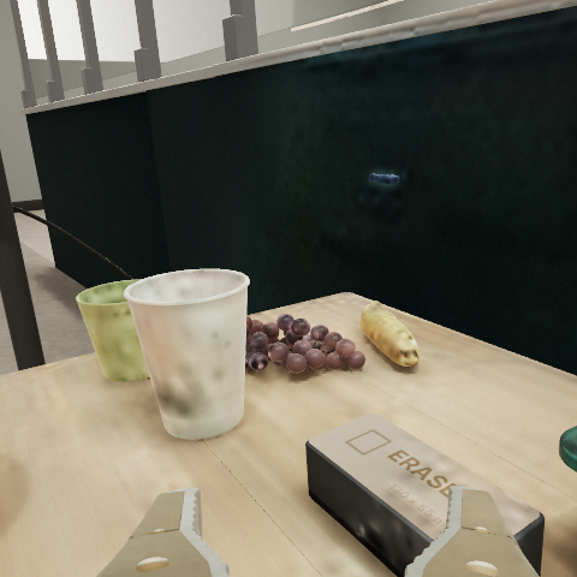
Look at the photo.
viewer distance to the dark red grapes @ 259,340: 501 millimeters
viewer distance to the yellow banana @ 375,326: 531 millimeters
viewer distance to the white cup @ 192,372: 372 millimeters
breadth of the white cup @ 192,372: 70 millimeters
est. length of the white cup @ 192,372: 128 millimeters
